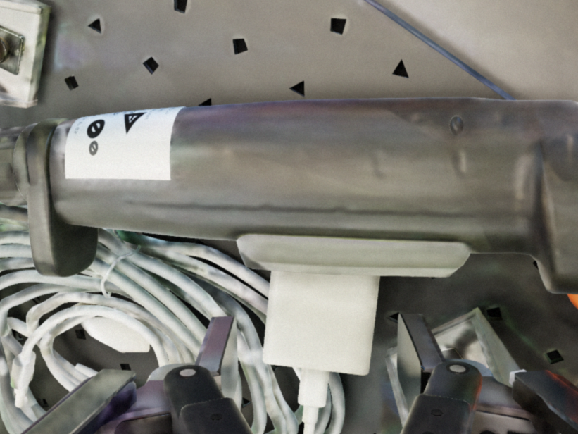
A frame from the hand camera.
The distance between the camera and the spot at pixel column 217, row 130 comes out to 19.5 centimetres.
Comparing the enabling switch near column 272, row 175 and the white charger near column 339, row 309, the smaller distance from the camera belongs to the enabling switch.
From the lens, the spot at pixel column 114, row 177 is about 20.5 centimetres away.
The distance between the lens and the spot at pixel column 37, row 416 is 31.8 centimetres.
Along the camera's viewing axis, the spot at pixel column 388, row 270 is 19.9 centimetres out.
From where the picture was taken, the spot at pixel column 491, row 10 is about 21.1 centimetres away.
